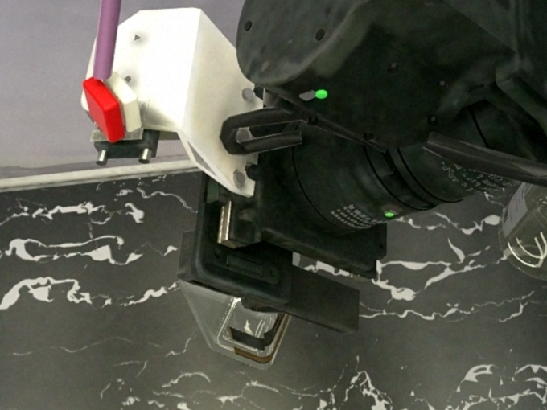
pixel (70,149) depth: 66.9 cm
camera depth of pixel (536,178): 20.2 cm
real distance pixel (536,354) to pixel (520,163): 45.0 cm
pixel (159,292) depth (from camera): 62.5 cm
camera-to-pixel (208,379) distance: 59.5 cm
